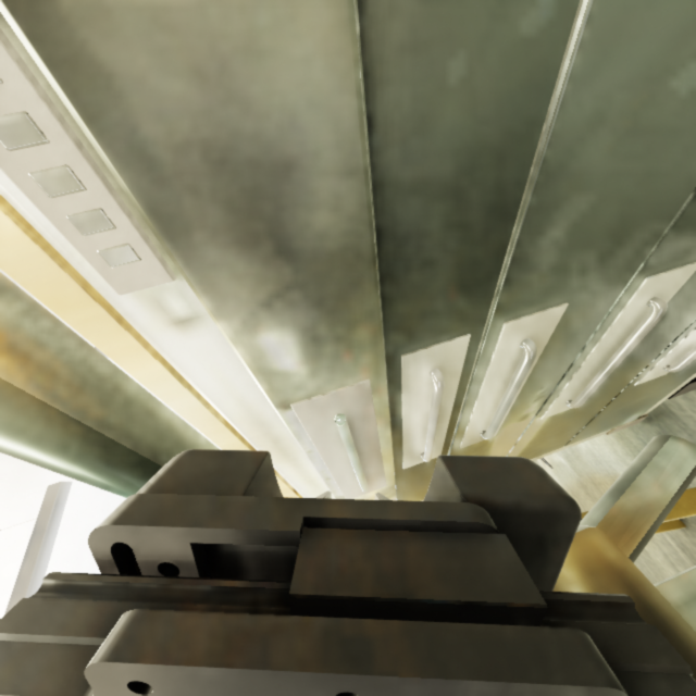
Of the point at (569, 189) and the point at (237, 301), the one with the larger depth is the point at (569, 189).
Of the two, the point at (206, 694) and the point at (368, 303), the farther is the point at (368, 303).
Judging by eye, the point at (500, 47) is 8 cm from the camera.
